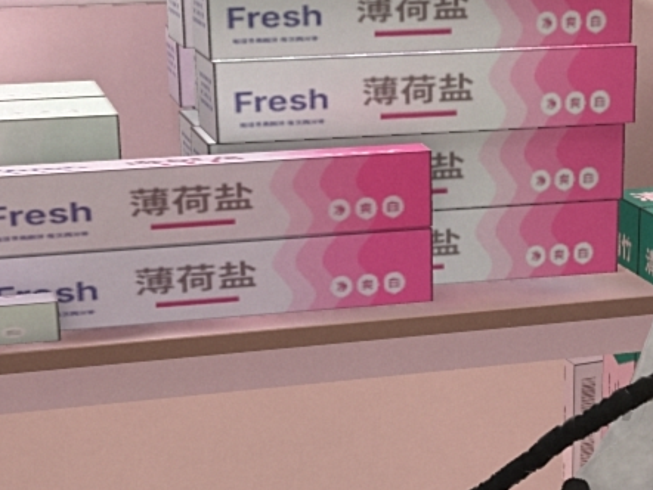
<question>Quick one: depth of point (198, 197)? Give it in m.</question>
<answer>0.794m</answer>
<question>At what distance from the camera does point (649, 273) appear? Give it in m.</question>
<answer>0.886m</answer>
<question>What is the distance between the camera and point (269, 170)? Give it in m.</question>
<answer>0.797m</answer>
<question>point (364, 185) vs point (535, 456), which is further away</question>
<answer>Point (364, 185)</answer>
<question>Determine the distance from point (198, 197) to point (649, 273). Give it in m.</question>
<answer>0.266m</answer>
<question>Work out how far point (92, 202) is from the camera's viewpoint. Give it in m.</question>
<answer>0.785m</answer>
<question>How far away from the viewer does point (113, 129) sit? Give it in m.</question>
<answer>0.823m</answer>
